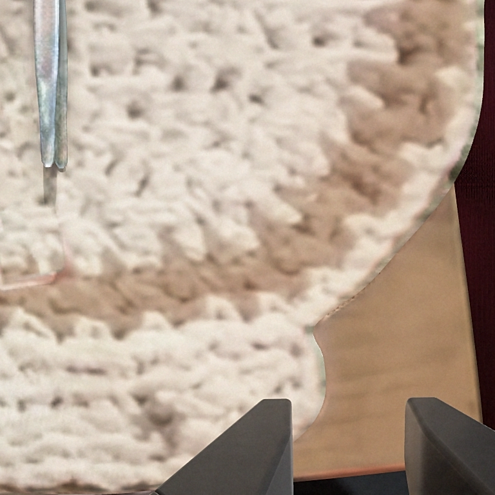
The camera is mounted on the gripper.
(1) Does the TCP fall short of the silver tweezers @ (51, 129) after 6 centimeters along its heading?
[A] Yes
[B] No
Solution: [A]
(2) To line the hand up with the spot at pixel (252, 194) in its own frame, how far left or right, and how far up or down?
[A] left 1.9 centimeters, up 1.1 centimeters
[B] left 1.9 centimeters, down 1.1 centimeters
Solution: [A]
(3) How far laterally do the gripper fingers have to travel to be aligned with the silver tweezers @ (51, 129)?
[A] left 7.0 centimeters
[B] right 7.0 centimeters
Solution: [A]
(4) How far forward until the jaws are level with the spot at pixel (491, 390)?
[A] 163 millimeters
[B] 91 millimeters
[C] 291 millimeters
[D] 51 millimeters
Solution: [C]
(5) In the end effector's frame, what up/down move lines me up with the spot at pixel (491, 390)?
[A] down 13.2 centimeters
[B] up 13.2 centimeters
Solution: [A]
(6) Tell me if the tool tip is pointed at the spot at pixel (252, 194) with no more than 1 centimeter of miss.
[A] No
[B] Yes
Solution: [A]
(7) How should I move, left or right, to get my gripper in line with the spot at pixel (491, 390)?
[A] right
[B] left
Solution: [A]
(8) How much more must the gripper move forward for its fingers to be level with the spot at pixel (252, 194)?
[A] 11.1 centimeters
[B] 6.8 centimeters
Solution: [A]
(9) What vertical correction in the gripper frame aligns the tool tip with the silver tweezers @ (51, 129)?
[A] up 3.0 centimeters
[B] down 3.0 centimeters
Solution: [A]
